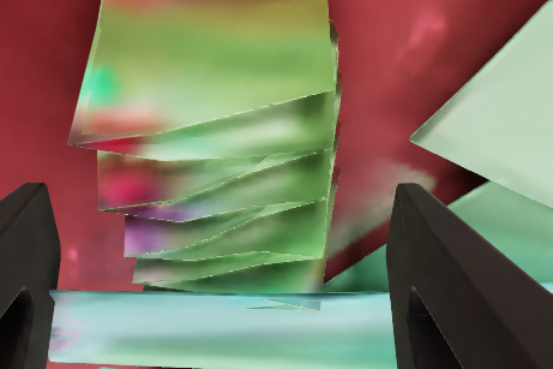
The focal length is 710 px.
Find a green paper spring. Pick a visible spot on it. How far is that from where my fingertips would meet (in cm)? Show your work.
Where the fingertips would meet: at (222, 216), depth: about 10.3 cm
Green paper spring: at (205, 149), depth: about 8.8 cm
Forward = object depth - fingertip depth = 8.8 - 10.3 = -1.5 cm
Right of the fingertips: about -0.2 cm
Down from the fingertips: about -0.9 cm
Straight-line distance = sqrt(forward^2 + right^2 + down^2) = sqrt((-1.5)^2 + (-0.2)^2 + (-0.9)^2) = 1.8 cm
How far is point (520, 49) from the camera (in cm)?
10.3
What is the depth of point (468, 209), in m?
0.130
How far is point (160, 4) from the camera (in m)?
0.098
